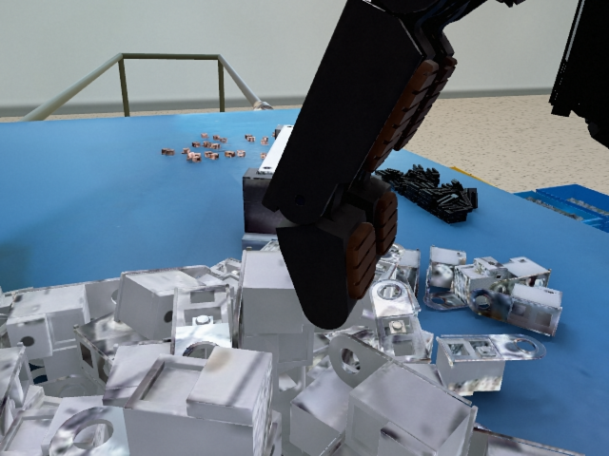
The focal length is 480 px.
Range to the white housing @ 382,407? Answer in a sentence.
The white housing @ 382,407 sits 4.4 in from the camera.
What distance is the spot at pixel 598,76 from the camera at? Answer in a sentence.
From where the picture was taken, the spot at pixel 598,76 is about 4.7 in away.
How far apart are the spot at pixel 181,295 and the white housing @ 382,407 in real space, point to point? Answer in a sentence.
In the real scene, the spot at pixel 181,295 and the white housing @ 382,407 are separated by 2.9 in, point to point.
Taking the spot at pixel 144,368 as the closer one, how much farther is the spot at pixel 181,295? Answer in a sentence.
The depth of the spot at pixel 181,295 exceeds that of the spot at pixel 144,368 by 1.1 in.
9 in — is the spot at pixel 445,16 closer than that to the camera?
Yep.
